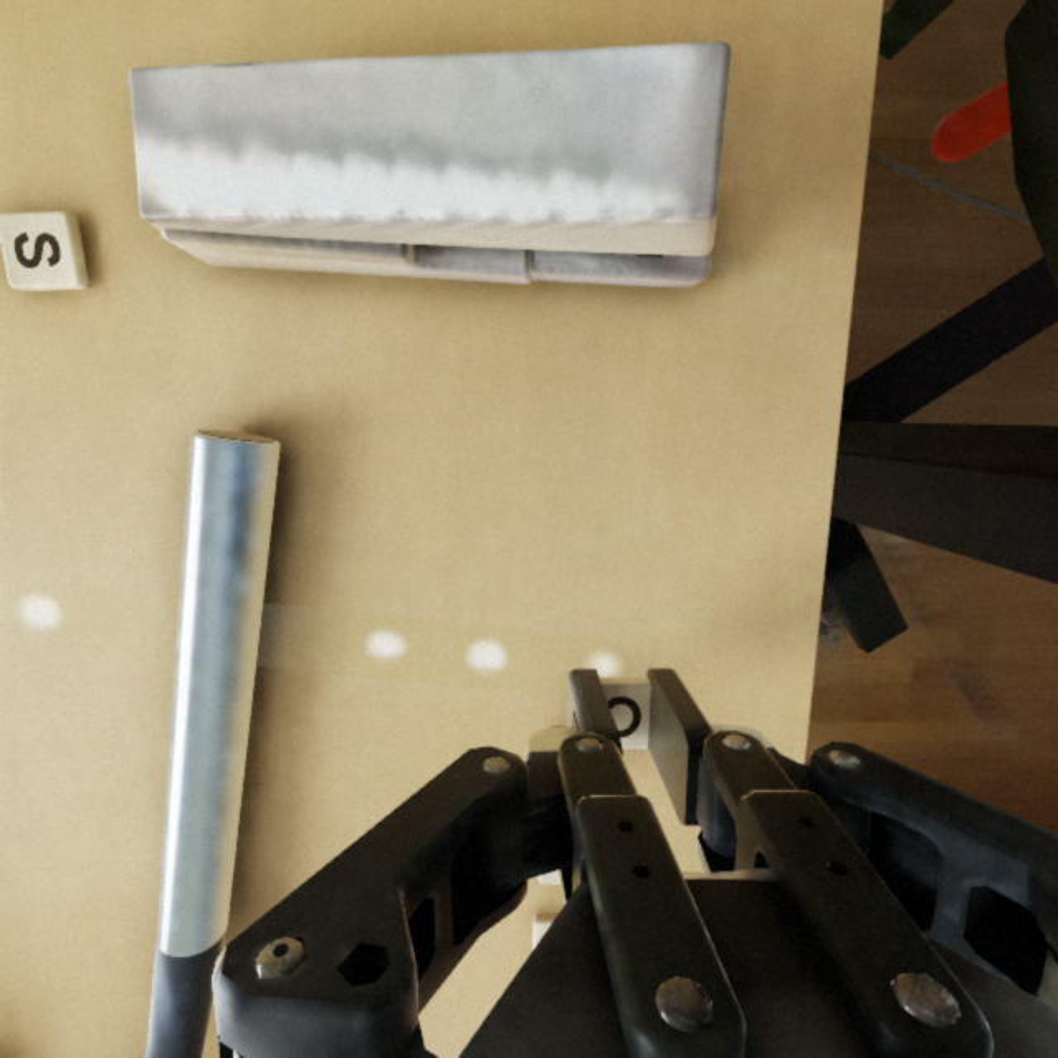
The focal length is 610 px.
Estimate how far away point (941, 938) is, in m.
0.10
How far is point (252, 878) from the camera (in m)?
0.21
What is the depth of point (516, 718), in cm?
20.1
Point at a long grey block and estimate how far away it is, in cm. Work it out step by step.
Pixel: (476, 202)
Endpoints: (139, 188), (720, 163)
Size in pixels = √((720 − 139)² + (188 − 163)²) = 582 px
Actual size ≈ 12.1 cm
Distance from the camera = focal length × actual size ÷ size in pixels = 610 × 12.1 ÷ 582 = 12.7 cm
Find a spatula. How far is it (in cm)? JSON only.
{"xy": [205, 754], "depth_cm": 17.4}
